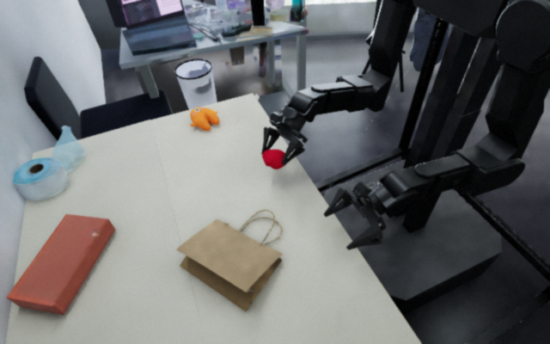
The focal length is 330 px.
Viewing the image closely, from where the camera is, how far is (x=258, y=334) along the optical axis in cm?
70.1

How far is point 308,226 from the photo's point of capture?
0.876 meters

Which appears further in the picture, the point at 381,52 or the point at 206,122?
the point at 206,122

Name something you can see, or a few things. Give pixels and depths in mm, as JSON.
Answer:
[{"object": "red plush toy", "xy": [272, 158], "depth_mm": 914}, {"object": "brown paper bag", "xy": [215, 251], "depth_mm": 776}, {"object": "light blue plastic roll", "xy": [48, 181], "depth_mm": 973}, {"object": "orange plush toy", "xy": [203, 115], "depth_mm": 1162}, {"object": "red rectangular block", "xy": [86, 240], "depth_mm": 823}]

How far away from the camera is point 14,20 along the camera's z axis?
1.380 metres

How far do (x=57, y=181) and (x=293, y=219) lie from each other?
0.713 metres

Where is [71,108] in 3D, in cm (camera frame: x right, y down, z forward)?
(-101.0, -31.4, 165.0)

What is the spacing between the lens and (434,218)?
149.8 centimetres

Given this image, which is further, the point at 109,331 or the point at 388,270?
the point at 388,270

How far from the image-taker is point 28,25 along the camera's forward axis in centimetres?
153.3

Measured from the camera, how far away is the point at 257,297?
75.6cm

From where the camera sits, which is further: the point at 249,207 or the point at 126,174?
the point at 126,174

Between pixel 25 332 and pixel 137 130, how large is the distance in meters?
0.685

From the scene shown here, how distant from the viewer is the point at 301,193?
3.131 ft

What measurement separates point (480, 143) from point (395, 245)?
2.180ft

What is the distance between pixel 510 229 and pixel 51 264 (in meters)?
1.812

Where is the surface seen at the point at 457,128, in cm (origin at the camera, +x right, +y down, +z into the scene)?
(56.2, -13.4, 102.2)

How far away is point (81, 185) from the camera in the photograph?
1023mm
